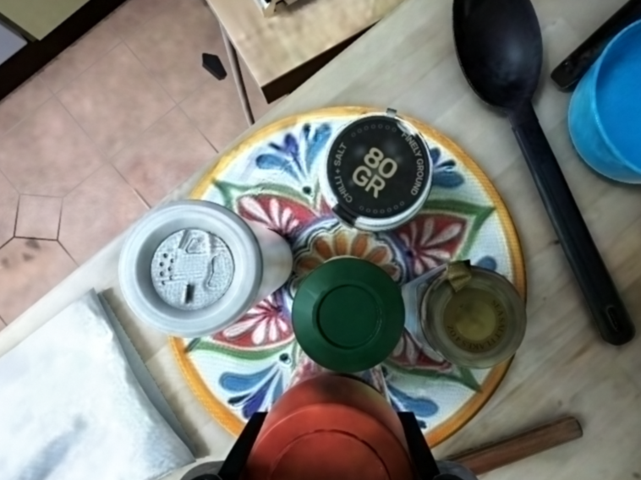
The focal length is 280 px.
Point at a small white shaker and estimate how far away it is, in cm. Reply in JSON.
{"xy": [194, 257], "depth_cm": 10.1}
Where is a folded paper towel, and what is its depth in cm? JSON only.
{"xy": [79, 443], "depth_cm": 20.1}
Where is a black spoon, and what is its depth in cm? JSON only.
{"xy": [501, 44], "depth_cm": 22.2}
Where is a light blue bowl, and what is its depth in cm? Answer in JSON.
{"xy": [621, 128], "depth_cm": 22.2}
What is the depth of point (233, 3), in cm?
28.9
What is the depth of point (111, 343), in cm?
20.4
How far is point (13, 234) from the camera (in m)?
1.136
